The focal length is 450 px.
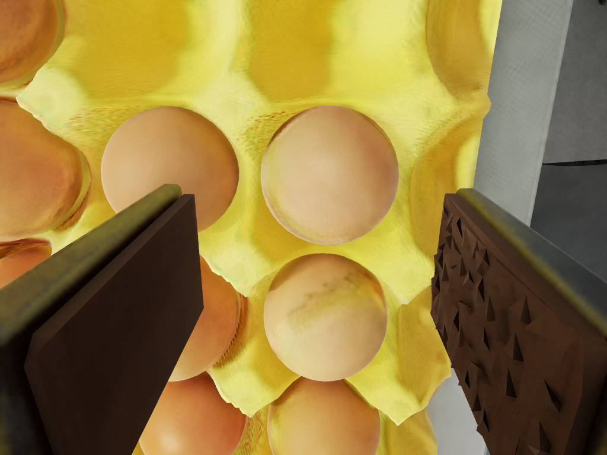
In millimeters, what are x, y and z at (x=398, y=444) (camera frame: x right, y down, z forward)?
(38, 87, 182)

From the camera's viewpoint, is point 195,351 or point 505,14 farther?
point 505,14

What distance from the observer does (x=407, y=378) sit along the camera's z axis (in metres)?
0.15

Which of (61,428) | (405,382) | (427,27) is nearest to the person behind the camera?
(61,428)

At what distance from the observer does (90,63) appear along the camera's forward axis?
0.444 feet

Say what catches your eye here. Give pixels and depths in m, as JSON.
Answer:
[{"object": "brown egg", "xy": [340, 336], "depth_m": 0.137}]

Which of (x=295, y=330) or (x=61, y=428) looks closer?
(x=61, y=428)

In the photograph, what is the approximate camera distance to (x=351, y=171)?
120mm

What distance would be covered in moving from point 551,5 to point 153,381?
0.614 ft

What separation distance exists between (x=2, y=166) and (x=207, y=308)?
7.1 centimetres

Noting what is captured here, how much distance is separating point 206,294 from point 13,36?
0.09 meters

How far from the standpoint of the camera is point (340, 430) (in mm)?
154

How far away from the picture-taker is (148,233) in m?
0.06

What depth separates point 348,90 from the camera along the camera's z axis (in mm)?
140

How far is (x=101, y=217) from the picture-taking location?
147 millimetres

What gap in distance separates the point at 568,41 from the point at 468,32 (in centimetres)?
53.0

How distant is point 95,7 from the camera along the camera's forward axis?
138mm

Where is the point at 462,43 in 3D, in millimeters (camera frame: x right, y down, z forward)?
(47, -55, 134)
